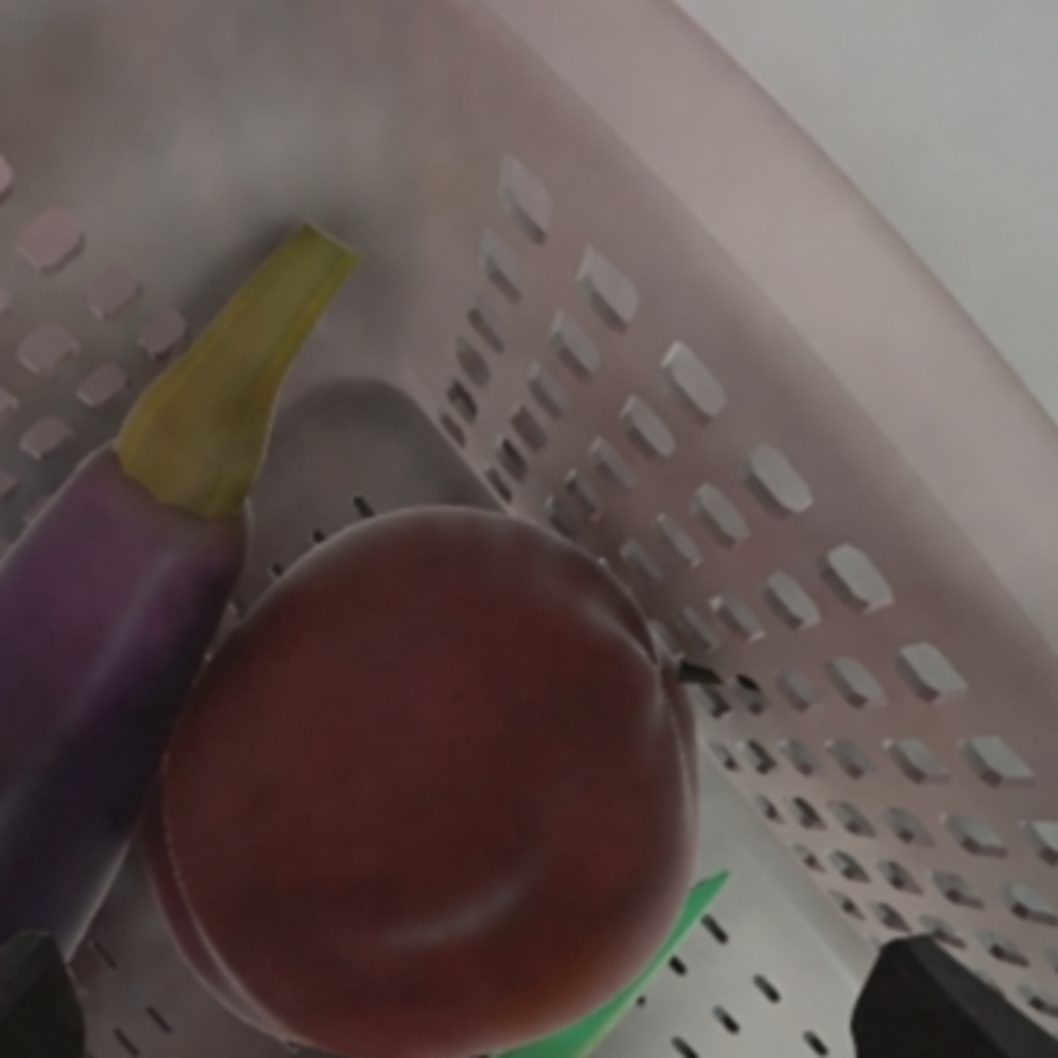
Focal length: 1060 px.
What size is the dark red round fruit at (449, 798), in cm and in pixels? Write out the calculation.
True span ≈ 6.3 cm
Edges: (190, 693), (686, 894)
Span in the image = √((686 − 190)² + (894 − 693)²) = 535 px
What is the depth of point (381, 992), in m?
0.11
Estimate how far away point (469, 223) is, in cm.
10.0
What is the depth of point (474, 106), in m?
0.08
